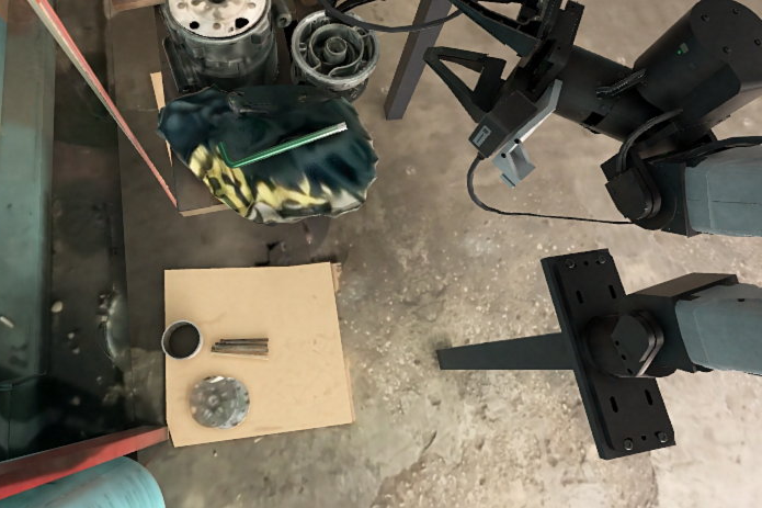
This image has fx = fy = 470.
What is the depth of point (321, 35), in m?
0.597
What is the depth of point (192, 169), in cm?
52.6
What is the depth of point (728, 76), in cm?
30.7
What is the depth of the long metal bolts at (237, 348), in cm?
97.3
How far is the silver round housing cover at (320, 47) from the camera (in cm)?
57.0
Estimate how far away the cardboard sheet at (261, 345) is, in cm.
98.3
